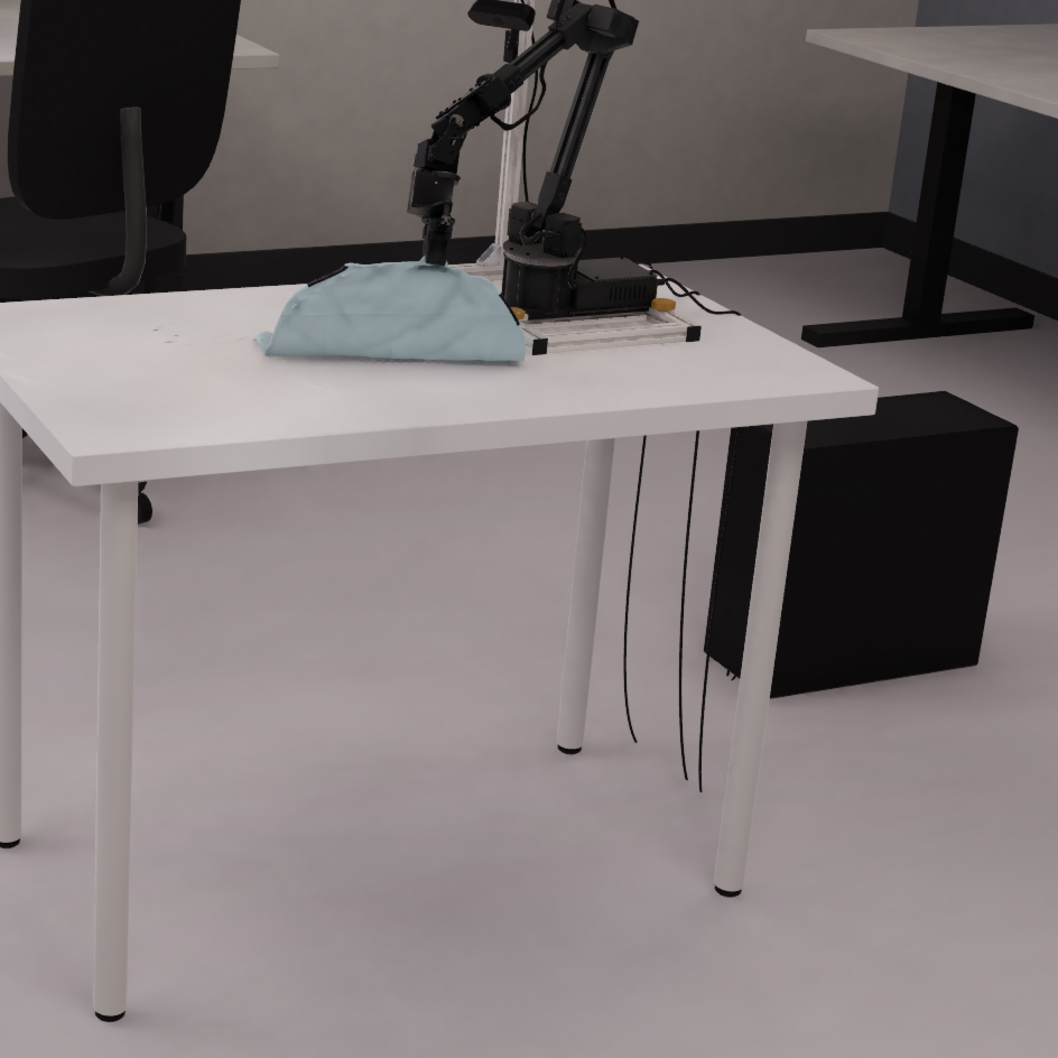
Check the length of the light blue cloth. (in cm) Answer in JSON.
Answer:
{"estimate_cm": 27}
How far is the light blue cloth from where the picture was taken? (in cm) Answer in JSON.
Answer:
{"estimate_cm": 266}
